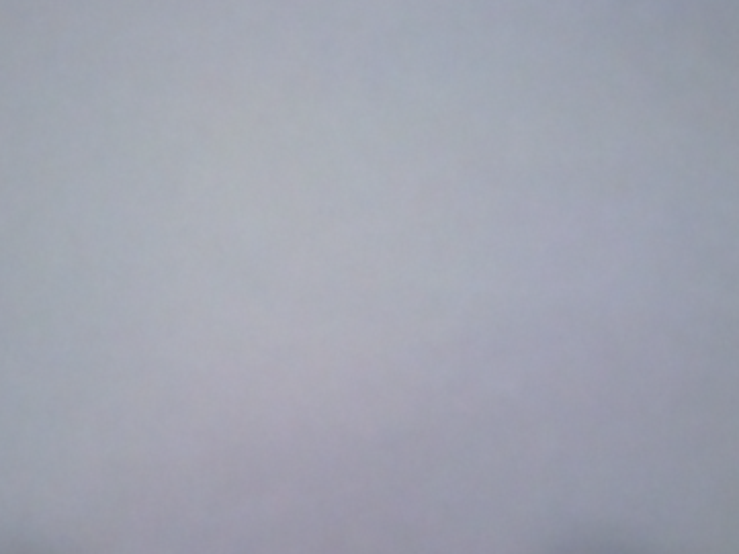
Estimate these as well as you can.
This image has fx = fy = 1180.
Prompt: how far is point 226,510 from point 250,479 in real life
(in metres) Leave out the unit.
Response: 0.005

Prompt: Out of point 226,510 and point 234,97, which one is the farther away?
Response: point 234,97

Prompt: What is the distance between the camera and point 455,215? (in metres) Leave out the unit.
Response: 0.161

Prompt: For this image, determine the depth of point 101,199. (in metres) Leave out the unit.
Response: 0.159

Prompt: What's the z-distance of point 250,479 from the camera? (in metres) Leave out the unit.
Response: 0.143

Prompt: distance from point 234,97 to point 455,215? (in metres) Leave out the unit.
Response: 0.036

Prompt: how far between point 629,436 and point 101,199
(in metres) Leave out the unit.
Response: 0.076

